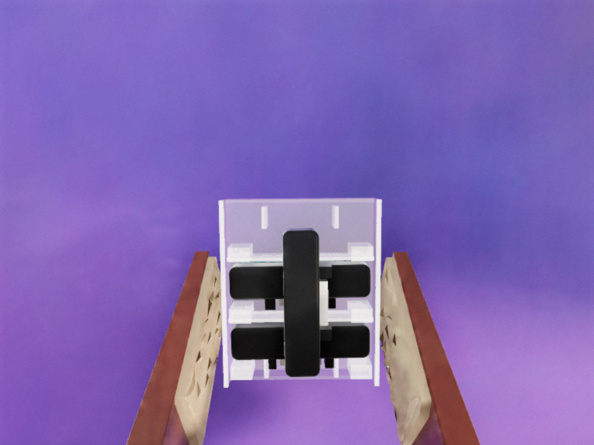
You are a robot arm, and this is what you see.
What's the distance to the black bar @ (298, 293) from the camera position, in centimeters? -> Depth: 10.2 centimeters.
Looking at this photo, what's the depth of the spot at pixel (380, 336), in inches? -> Roughly 4.2 inches.
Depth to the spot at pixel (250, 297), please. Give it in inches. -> About 4.3 inches.
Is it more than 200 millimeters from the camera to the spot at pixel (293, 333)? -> Nope.
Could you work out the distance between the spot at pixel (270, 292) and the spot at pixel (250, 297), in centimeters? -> Somewhere around 0.6 centimeters.
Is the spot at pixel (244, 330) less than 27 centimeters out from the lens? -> Yep.
